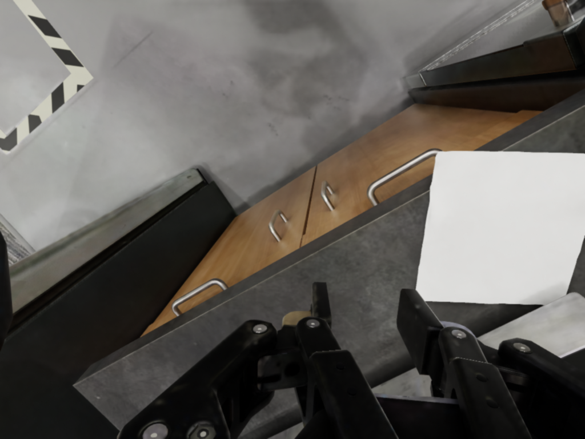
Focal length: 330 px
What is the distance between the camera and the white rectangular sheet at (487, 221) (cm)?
32.1
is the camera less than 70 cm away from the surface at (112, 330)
yes
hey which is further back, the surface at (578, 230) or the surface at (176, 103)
surface at (176, 103)
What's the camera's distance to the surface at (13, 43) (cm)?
113.9
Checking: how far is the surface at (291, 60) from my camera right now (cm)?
106.7
